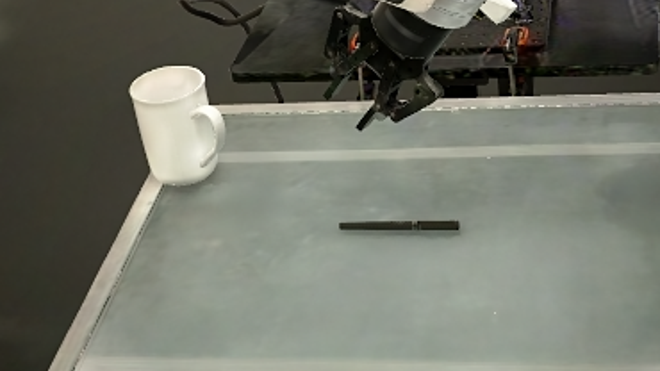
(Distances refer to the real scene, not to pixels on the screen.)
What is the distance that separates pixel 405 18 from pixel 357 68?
1.841ft

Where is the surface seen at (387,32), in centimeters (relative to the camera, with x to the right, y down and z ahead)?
(5.6, -14.8, 123.8)

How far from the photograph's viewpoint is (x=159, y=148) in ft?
4.934

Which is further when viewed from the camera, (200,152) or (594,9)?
(594,9)

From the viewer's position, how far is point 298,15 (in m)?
1.957

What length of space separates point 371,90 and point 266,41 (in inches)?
7.51

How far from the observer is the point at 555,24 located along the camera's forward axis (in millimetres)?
1817

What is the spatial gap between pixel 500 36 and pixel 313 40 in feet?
0.915

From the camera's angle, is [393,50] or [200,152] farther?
[200,152]

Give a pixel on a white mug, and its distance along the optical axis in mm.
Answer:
(177, 147), 1499 mm

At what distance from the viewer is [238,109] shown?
66.47 inches

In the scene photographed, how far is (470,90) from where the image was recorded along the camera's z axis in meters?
1.843

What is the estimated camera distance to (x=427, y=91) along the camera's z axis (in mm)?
1275

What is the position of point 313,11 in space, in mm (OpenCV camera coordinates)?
(-26, -267, 1961)

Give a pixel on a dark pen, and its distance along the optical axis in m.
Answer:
[361, 223], 1.414 m

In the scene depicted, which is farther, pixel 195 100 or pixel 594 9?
pixel 594 9

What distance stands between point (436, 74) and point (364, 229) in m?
0.407

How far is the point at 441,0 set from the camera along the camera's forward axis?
46.60 inches

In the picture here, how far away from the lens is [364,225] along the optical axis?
4.634 ft
